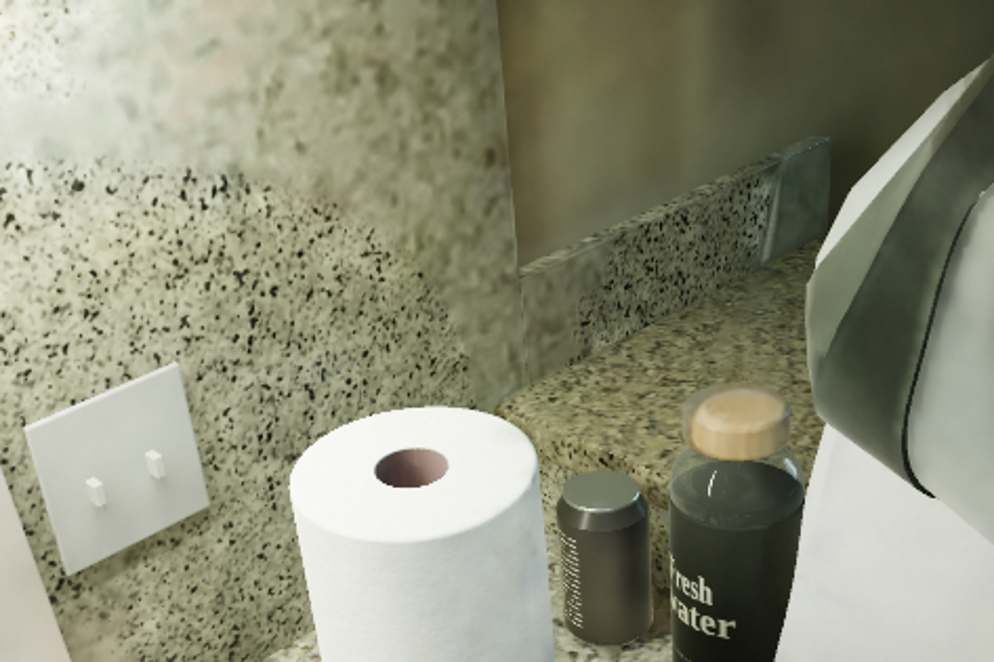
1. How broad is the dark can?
2.6 in
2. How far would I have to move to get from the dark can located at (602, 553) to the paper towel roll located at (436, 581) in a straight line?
12.4 in
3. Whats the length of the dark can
5.1 in
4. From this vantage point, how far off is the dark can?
36.1 in
